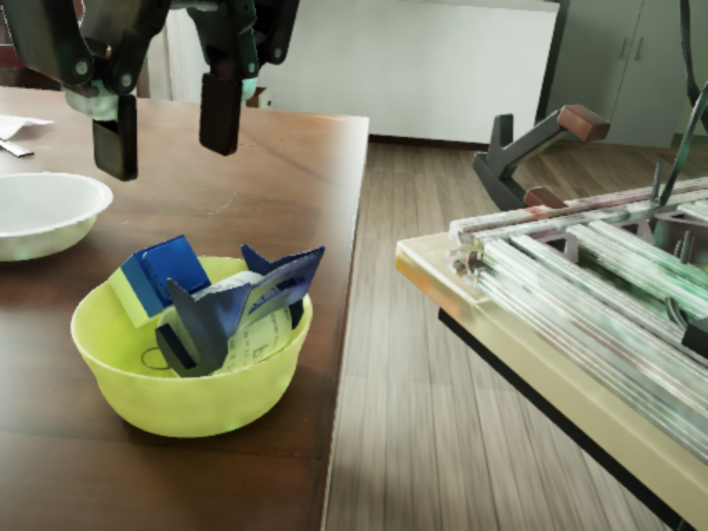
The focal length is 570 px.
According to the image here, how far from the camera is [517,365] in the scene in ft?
1.181

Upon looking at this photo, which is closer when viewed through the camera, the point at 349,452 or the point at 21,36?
the point at 21,36

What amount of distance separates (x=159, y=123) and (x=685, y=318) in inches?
28.16

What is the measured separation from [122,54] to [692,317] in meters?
0.339

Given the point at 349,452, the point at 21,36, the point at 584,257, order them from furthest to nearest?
1. the point at 349,452
2. the point at 584,257
3. the point at 21,36

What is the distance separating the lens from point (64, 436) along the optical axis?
0.909 ft

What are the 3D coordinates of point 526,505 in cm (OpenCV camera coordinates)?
(35.8, 49.9, 118.9)

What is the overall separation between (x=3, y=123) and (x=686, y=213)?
0.804 metres

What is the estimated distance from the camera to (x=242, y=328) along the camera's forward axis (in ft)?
0.896

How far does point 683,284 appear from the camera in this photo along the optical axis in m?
0.354

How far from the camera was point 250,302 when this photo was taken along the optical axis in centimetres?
26.1

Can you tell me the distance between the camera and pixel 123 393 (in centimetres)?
26.0

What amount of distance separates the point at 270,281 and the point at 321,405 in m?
0.084

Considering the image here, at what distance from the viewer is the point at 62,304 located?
1.249 ft

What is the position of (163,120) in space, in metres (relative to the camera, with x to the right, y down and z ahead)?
(-0.278, -0.212, 0.836)

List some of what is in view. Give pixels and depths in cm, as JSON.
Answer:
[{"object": "white napkin", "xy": [7, 125], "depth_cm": 75.2}, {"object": "tape dispenser", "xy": [244, 315], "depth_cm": 26.4}, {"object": "white dish", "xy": [25, 203], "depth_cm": 49.5}]

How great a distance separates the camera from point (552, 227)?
16.47 inches

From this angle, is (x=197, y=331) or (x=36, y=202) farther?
(x=36, y=202)
